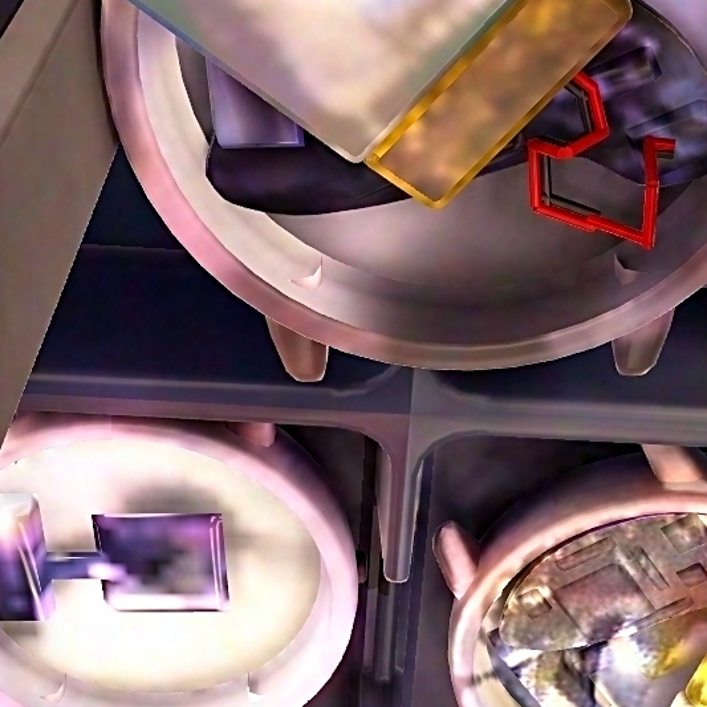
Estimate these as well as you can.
**I need to know which of the surface at x=238, y=264 and the filled watch case at pixel x=661, y=703 is farther from the camera.**
The filled watch case at pixel x=661, y=703

**I need to know which of the surface at x=68, y=638 and the surface at x=414, y=297 is farther from the camera.**
The surface at x=68, y=638

**I need to know which of the surface at x=231, y=102 and the surface at x=74, y=581 is farther from the camera.**
The surface at x=74, y=581

**I need to know which of the surface at x=446, y=636 and the surface at x=374, y=175 is farther from the camera.**
The surface at x=446, y=636

